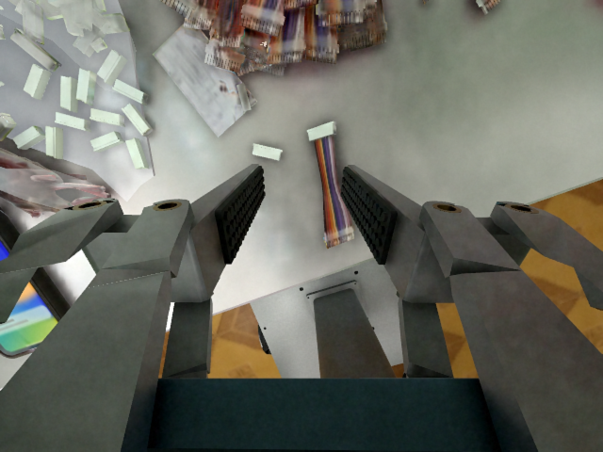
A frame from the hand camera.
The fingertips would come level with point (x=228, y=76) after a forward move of 2 inches.
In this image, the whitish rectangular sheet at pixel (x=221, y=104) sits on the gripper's left.
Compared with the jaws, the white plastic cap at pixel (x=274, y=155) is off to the left.
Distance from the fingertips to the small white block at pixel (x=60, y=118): 7 inches.
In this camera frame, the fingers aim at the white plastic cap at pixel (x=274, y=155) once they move up.
